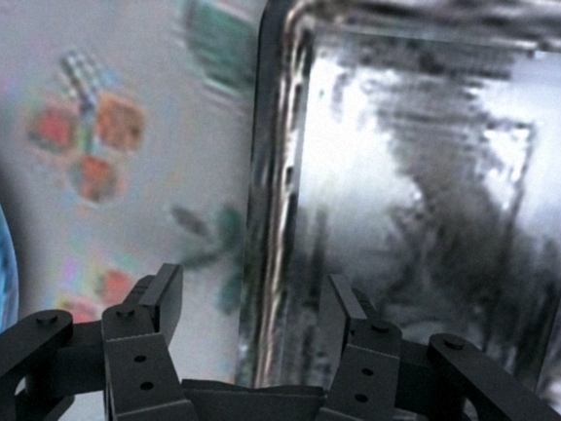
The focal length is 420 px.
depth from camera for the spot at 270,306
1: 131 millimetres
2: 204 millimetres
3: 84 millimetres
4: 318 millimetres
2: 204 millimetres
the depth at the spot at 479,410?
1: 55 millimetres
2: 94 millimetres
2: 94 millimetres
What distance separates the spot at 401,102 from the spot at 533,200?
1: 80 millimetres
2: 42 millimetres
3: 22 millimetres
4: 12 millimetres
1: 80 millimetres
Measure the straight-line distance from the spot at 258,381 to the spot at 479,410.
1: 135 millimetres
2: 255 millimetres
1: 135 millimetres
What's the distance from my viewpoint to the spot at 533,200?
1: 204 millimetres
2: 738 millimetres
3: 107 millimetres
4: 388 millimetres
1: 204 millimetres
